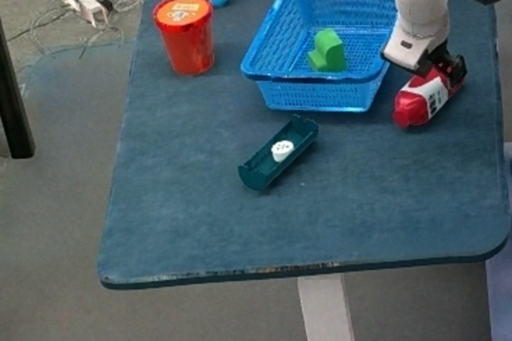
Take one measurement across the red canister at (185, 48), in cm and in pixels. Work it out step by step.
Actual size ≈ 8.7 cm
Edge pixels: (168, 52), (212, 44)
Apparent size = sqrt((212 - 168)^2 + (52 - 44)^2) = 45 px
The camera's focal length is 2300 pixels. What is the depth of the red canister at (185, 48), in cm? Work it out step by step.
Depth = focal length * actual size / apparent size = 2300 * 8.7 / 45 = 444.7 cm
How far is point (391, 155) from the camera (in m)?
4.14
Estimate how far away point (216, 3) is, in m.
4.67
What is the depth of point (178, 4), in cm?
448.6
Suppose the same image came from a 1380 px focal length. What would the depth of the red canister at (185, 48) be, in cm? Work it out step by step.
Depth = focal length * actual size / apparent size = 1380 * 8.7 / 45 = 266.8 cm
